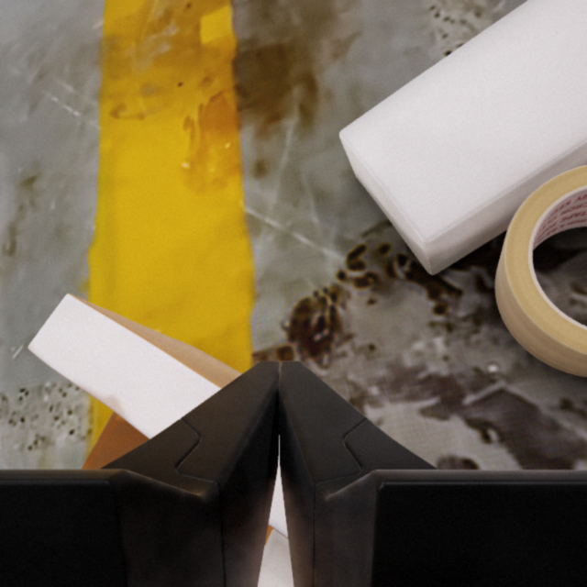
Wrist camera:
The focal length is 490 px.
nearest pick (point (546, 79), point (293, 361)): Point (293, 361)
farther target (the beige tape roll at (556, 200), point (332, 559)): The beige tape roll at (556, 200)
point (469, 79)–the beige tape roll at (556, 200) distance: 9 cm
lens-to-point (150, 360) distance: 20 cm
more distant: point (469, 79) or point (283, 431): Point (469, 79)
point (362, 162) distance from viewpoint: 28 cm
